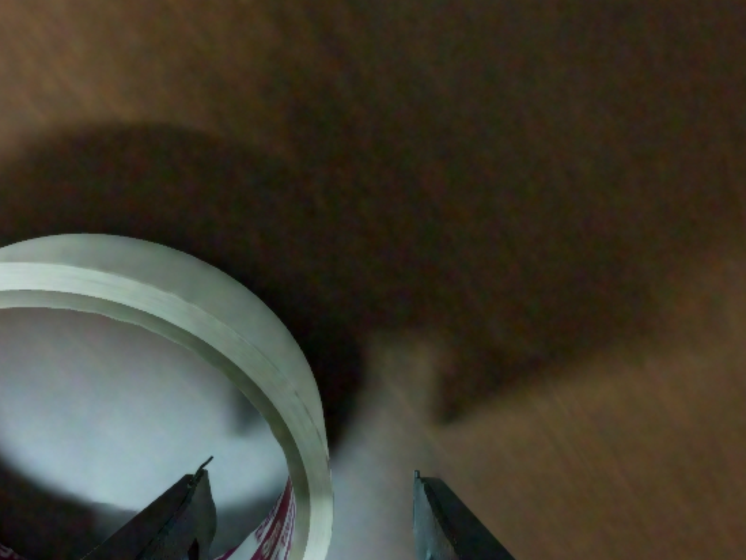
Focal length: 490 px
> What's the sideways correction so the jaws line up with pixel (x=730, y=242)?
My estimate is 0.087m to the right.
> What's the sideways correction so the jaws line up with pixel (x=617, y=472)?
My estimate is 0.073m to the right.
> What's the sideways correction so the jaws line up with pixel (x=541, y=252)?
My estimate is 0.046m to the right.
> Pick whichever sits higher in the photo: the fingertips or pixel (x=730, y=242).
In the photo, pixel (x=730, y=242) appears higher than the fingertips.
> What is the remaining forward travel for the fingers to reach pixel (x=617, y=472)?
0.022m more.
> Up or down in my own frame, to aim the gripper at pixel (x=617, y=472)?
It's down in the gripper's frame.
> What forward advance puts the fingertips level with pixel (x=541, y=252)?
About 0.025m.
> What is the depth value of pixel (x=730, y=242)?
Somewhere near 0.103m.
